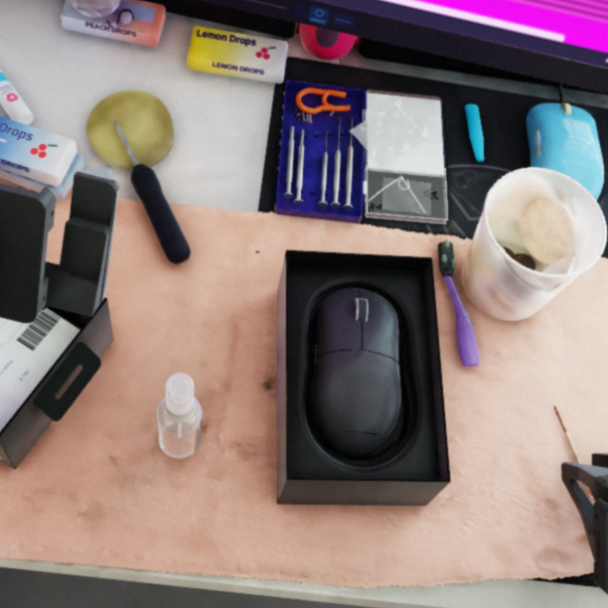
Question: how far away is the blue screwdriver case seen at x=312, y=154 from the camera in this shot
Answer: Approximately 78 cm

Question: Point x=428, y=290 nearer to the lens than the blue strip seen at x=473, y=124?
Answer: Yes

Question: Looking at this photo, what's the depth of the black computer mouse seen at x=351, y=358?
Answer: Approximately 62 cm

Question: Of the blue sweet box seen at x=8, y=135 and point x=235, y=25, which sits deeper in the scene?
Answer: Point x=235, y=25

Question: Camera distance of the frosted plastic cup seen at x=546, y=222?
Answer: Approximately 70 cm

